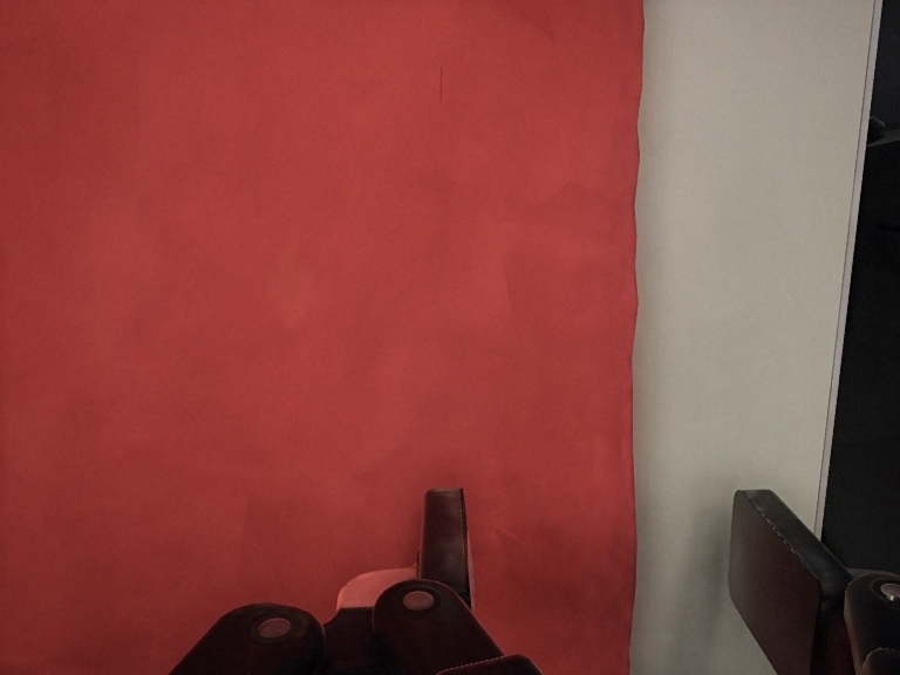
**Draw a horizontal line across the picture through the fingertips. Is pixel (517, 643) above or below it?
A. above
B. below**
B.

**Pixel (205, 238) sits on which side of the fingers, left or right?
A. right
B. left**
B.

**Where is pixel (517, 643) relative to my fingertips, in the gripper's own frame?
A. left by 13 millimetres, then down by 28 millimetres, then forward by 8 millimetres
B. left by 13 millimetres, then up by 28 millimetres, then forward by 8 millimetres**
A.

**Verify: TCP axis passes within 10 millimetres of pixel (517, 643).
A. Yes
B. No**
B.

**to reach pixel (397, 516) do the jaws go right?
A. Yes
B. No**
B.

